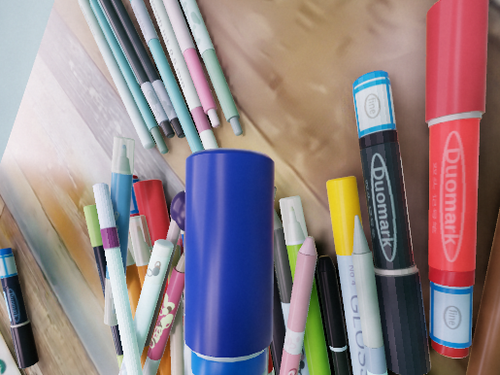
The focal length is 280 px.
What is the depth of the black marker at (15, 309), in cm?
33.5
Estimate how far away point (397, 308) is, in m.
0.126
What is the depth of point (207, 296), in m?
0.055
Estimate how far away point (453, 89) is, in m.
0.107
